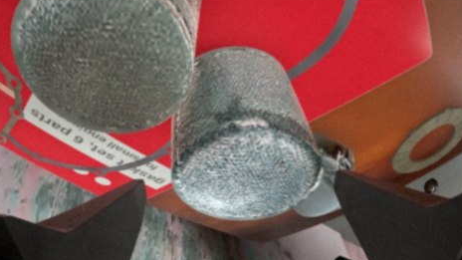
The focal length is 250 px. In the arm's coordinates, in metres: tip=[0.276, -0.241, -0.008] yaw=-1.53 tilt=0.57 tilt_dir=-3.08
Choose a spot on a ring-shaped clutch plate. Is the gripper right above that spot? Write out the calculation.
Ring-shaped clutch plate: at (452, 118)
Where the gripper would land: (232, 100)
Gap right in the image ≈ 0.213 m
Gap up in the image ≈ -0.024 m
Image right, in the arm's axes = (cos(yaw), sin(yaw)) = (cos(-1.53), sin(-1.53)) = (0.041, -0.999)
Image up, in the arm's axes = (-sin(yaw), cos(yaw)) = (0.999, 0.041)
Move = gap right · image right + gap up · image up = 0.213 · (0.041, -0.999) + (-0.024) · (0.999, 0.041) = (-0.015, -0.214) m
Target = tip + move = (0.276, -0.241) + (-0.015, -0.214) = (0.261, -0.455) m
Length of the move = √((-0.015)² + (-0.214)²) = 0.215 m
Lined up (within 0.02 m)? 0.215 ≥ 0.02, so no
